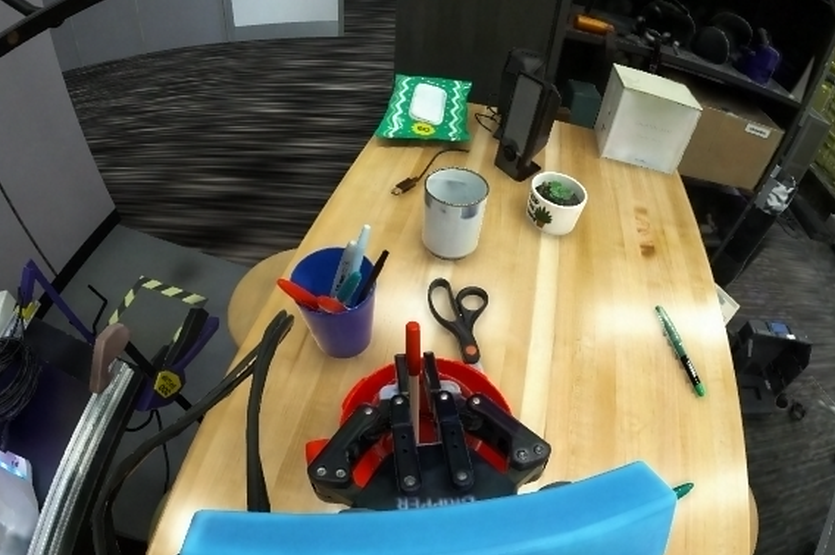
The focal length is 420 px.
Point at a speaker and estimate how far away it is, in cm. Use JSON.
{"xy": [535, 124], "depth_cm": 58.4}
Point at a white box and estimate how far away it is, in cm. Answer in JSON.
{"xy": [626, 113], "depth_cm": 66.5}
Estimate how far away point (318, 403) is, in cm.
38.8
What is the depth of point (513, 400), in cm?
40.9
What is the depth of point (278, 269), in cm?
90.4
